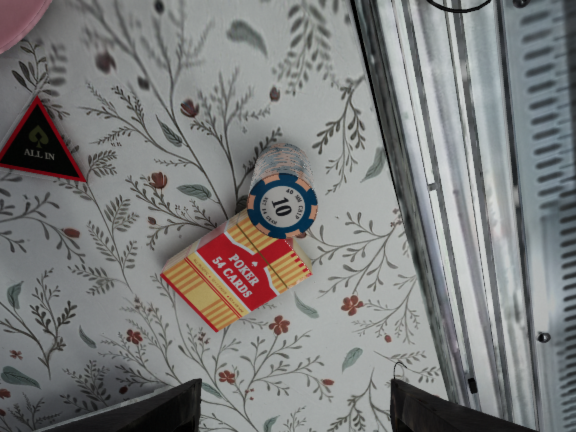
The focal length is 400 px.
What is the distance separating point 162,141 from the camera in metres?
0.278

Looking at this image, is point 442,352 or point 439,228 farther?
point 442,352

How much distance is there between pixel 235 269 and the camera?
294 mm

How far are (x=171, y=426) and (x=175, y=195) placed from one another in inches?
7.63

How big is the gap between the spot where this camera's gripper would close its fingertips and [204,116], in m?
0.189

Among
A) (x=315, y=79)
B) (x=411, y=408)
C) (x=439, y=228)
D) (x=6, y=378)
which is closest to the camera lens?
(x=411, y=408)

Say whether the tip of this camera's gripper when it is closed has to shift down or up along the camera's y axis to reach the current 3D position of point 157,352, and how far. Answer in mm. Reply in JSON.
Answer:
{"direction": "down", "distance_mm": 48}

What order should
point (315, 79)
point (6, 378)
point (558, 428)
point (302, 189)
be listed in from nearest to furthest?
point (302, 189)
point (315, 79)
point (6, 378)
point (558, 428)

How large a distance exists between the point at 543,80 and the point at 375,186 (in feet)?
0.418

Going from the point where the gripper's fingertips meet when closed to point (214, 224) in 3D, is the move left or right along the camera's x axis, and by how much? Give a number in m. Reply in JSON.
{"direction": "left", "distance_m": 0.058}

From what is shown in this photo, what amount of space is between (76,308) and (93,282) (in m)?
0.031

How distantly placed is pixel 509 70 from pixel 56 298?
1.221 feet

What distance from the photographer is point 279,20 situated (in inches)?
9.78

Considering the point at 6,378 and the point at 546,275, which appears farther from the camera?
the point at 6,378

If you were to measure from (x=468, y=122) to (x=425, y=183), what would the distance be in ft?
0.169

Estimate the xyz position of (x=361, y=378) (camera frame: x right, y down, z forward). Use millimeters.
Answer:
(67, 149, 367)

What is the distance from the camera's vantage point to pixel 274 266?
0.962 feet

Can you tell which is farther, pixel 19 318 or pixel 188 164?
pixel 19 318

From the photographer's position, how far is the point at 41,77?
0.261m

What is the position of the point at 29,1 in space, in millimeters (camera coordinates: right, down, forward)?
(-148, -123, 236)

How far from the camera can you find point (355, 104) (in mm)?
269

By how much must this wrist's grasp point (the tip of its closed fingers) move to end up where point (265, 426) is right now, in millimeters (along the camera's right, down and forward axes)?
(-24, 133, 235)

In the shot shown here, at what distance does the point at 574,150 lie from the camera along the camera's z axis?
0.906ft

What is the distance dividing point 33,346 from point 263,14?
0.324m

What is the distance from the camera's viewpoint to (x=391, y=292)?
1.081ft

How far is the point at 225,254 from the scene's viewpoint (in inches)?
11.37

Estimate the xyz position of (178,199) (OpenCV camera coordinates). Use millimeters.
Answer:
(-79, -12, 295)
